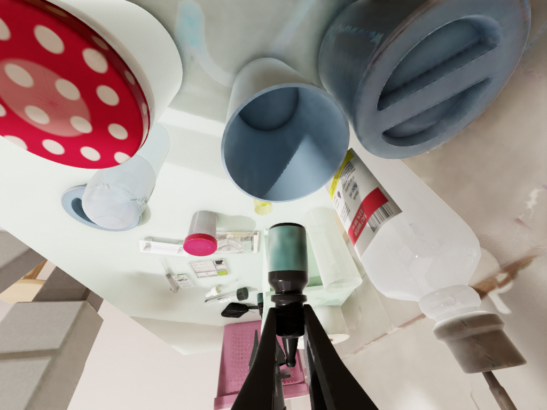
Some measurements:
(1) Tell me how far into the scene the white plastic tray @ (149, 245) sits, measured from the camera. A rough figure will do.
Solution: Approx. 37 cm
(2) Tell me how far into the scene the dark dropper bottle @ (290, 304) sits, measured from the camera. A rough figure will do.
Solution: Approx. 10 cm
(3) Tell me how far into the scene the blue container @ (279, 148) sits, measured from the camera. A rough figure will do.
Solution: Approx. 22 cm
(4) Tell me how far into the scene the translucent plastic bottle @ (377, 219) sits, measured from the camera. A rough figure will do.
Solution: Approx. 15 cm
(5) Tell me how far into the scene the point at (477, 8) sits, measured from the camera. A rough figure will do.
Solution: Approx. 9 cm
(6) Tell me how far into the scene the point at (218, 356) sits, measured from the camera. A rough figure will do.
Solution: Approx. 135 cm
